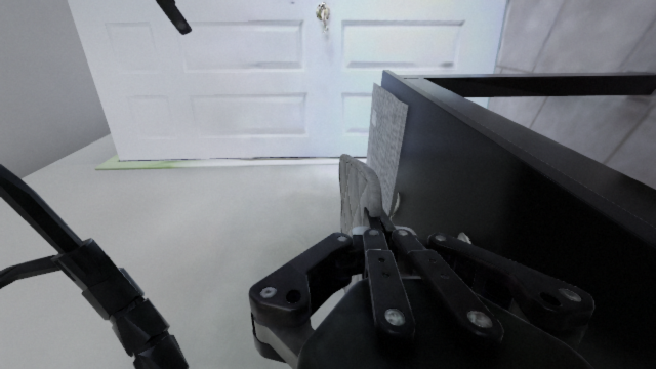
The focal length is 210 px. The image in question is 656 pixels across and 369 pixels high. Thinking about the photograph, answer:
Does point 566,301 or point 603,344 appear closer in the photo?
point 566,301

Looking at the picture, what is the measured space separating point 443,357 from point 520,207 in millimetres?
186

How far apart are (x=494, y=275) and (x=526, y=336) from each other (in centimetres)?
3.2

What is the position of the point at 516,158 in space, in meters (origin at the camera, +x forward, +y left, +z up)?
(0.189, -0.166, 0.023)

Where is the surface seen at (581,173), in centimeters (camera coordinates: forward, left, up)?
(18.9, -22.3, 0.9)

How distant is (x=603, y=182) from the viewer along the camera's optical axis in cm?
17.7

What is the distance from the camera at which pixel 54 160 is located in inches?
48.13

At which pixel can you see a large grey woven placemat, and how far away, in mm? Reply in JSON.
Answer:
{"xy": [384, 121], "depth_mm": 575}

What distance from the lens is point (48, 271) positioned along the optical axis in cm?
7.1

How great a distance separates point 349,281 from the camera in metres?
0.12

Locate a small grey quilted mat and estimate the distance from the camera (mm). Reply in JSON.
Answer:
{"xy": [357, 183], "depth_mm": 207}

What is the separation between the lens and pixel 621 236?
0.403 feet

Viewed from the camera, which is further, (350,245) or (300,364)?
(350,245)

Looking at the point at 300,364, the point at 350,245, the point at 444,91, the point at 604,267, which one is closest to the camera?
the point at 300,364

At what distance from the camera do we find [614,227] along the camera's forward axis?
0.13 m

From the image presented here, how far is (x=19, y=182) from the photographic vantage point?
5.7 centimetres

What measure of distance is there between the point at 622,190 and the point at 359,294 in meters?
0.24

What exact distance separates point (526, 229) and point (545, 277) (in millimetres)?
123

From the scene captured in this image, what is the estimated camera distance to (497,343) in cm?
6.0
